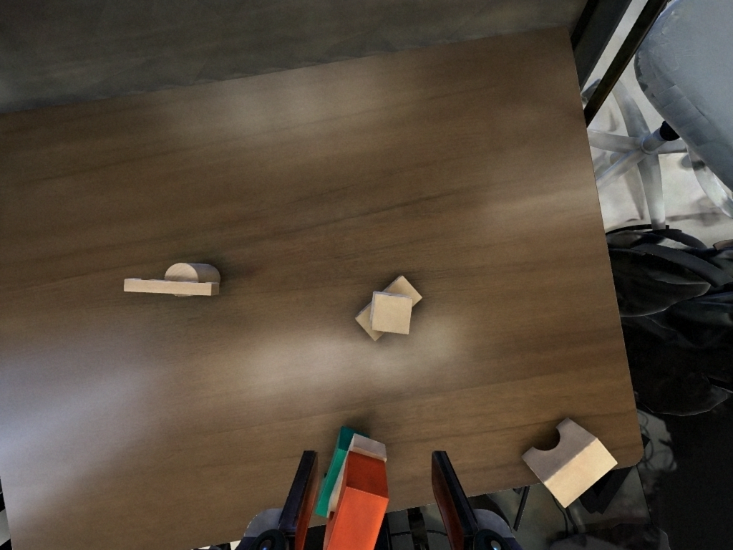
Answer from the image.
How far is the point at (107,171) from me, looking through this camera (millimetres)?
218
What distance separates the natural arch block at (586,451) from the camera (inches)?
7.6
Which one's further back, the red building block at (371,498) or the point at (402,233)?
point at (402,233)
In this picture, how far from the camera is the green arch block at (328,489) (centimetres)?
19.0
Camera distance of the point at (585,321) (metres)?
0.222
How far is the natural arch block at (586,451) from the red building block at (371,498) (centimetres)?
19.4
